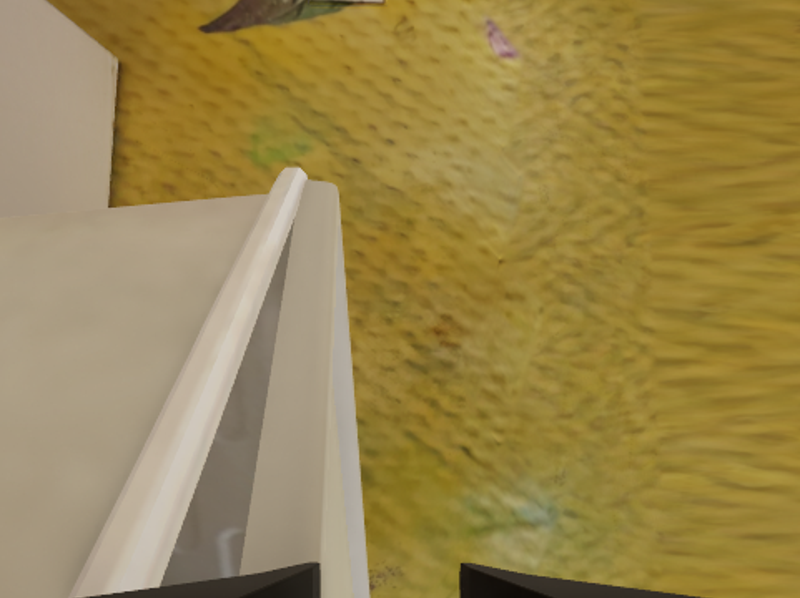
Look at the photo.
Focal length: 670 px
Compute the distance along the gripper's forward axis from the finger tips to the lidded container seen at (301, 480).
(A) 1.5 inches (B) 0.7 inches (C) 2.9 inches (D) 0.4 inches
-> C
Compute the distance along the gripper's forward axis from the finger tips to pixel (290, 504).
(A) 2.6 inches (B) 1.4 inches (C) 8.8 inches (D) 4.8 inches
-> A
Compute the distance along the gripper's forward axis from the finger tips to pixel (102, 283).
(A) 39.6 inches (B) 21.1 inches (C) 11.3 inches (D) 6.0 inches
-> D
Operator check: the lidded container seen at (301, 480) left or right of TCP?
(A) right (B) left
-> B
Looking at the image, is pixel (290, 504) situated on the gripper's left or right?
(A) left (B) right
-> A
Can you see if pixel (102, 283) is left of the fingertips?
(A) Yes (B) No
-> A
